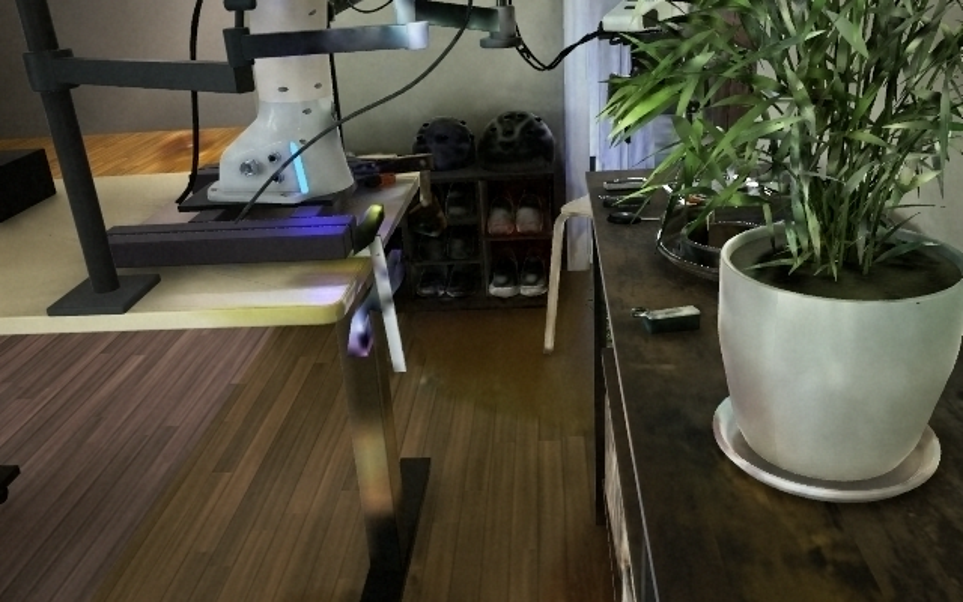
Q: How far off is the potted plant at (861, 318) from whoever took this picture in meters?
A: 0.54 m
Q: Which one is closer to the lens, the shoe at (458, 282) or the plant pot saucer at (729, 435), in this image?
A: The plant pot saucer
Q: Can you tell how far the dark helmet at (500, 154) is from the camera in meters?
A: 2.63 m
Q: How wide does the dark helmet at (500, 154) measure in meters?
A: 0.24 m
